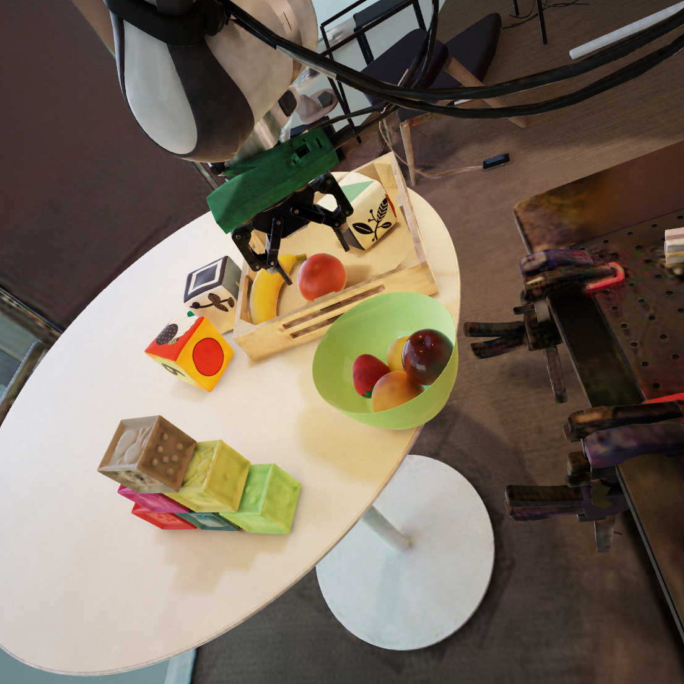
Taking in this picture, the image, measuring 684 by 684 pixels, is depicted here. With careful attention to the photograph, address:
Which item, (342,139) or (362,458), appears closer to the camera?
(342,139)

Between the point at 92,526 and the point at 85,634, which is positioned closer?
the point at 85,634

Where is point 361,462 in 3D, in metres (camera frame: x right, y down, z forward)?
(0.020, 0.128, 0.490)

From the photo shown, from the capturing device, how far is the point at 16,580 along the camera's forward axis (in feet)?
1.986

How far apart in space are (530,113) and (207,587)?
1.641ft

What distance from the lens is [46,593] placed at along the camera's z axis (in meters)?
0.568

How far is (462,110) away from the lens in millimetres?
267

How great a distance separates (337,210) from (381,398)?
257 millimetres

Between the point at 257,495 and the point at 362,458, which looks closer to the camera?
the point at 257,495

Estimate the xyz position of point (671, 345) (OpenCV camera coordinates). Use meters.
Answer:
(0.315, 0.003, 0.452)

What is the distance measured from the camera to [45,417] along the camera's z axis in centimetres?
83.9

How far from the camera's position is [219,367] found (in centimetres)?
68.0

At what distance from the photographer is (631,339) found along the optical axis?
47.3 cm

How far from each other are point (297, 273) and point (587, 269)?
42.0 centimetres

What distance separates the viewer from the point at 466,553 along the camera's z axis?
1374 mm

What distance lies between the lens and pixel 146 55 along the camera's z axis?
11.95 inches

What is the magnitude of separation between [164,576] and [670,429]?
51.8cm
